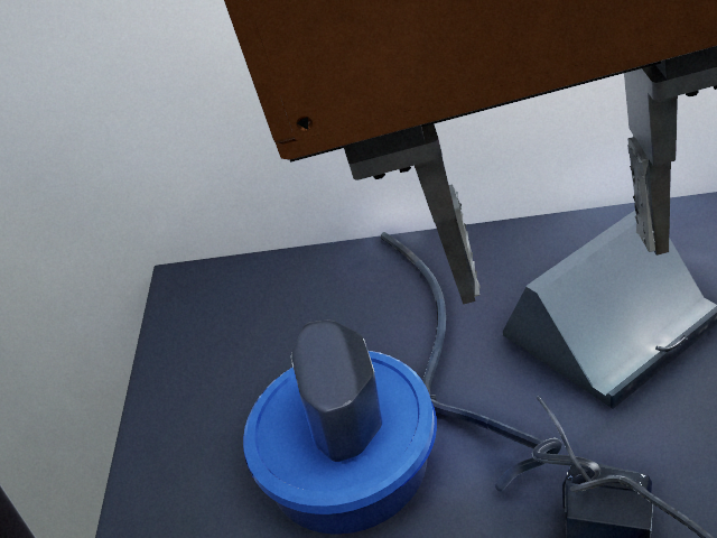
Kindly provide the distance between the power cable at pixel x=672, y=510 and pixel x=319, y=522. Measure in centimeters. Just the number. 16.4
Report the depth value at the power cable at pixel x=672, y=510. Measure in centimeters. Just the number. 37.0
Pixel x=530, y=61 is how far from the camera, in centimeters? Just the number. 26.7
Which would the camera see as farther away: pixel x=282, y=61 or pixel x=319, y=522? pixel x=319, y=522
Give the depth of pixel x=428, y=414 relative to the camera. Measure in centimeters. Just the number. 46.5
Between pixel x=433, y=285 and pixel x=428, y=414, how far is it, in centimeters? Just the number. 13.0
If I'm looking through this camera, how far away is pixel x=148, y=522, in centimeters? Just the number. 48.2
